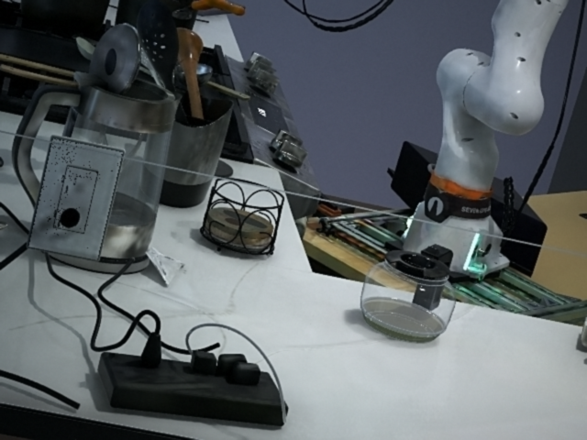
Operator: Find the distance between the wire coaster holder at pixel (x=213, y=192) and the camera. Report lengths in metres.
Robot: 2.53 metres.
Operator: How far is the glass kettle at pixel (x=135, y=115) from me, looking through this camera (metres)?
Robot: 2.23 metres.
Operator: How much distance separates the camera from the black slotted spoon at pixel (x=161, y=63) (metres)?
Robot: 2.48 metres.
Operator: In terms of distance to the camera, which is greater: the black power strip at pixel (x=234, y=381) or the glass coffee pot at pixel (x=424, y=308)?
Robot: The glass coffee pot.
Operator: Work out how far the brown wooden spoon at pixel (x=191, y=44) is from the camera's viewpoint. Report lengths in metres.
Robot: 2.77 metres.
